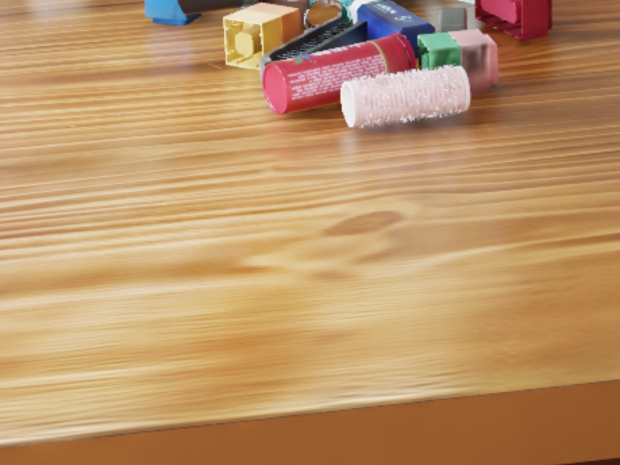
Judging from the image, how far is the pink hair roller located at (368, 103) from the yellow brick located at (257, 31)? 0.16 meters.
Distance between the spot at (58, 269) and the spot at (393, 142) please 0.25 meters.
What's the range from the camera to the yellow brick located at (257, 31)? 1.65 meters.
If you stretched a string from the spot at (83, 106) straight to the spot at (224, 234), how long would it be? 0.25 meters.
How far from the camera would you say the pink hair roller located at (368, 103) is? 1.52 meters.
Give me the depth of the spot at (58, 269). 1.34 meters.
What's the distance from my viewpoint to the spot at (616, 239)? 1.34 meters.
